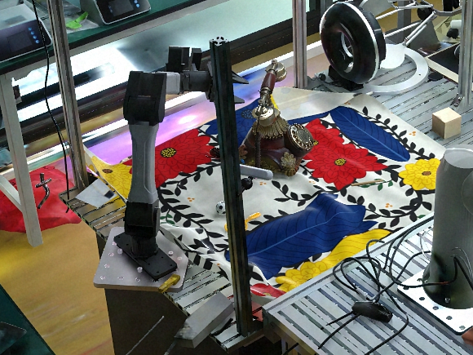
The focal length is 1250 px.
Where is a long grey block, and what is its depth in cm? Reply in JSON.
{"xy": [209, 311], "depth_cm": 296.7}
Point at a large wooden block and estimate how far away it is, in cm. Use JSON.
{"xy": [446, 126], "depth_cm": 353.1}
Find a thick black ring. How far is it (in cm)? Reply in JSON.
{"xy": [343, 34], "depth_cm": 378.0}
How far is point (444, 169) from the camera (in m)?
2.703
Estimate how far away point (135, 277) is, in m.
3.107
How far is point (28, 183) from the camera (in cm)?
429.4
